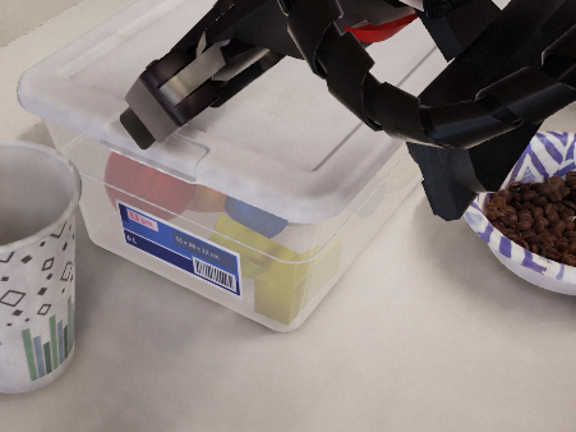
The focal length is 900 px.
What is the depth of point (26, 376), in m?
0.475
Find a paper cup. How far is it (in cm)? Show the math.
Pixel: (1, 201)
Edges: (1, 139), (1, 392)
Span in pixels = 392 − 139 = 253 px
Real span ≈ 13.4 cm
Distance from the camera = focal length × real span / span in pixels = 900 × 13.4 / 253 = 47.7 cm
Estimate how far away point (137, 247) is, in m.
0.545
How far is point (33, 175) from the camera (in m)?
0.475
